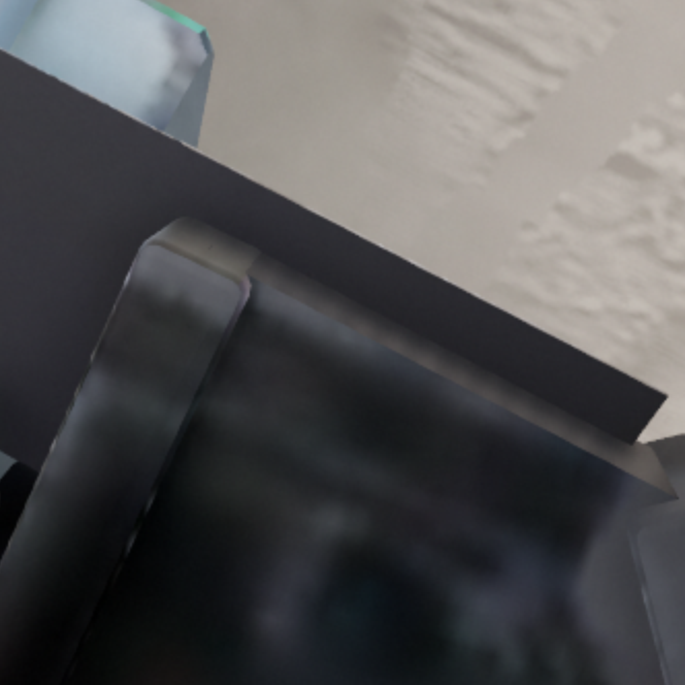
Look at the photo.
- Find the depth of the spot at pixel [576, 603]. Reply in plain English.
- The camera sees the spot at pixel [576, 603] at a depth of 9.6 centimeters.
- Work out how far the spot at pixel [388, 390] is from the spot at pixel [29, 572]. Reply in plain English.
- Taking depth into account, the spot at pixel [388, 390] and the spot at pixel [29, 572] are 2.9 centimeters apart.
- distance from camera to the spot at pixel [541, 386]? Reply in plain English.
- Measured from the camera, the spot at pixel [541, 386] is 10.2 centimeters away.
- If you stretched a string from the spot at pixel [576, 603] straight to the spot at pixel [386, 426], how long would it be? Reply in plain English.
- The direct distance between the spot at pixel [576, 603] and the spot at pixel [386, 426] works out to 1.9 centimeters.
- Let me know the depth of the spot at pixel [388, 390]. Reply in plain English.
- The spot at pixel [388, 390] lies at roughly 9.4 centimeters from the camera.
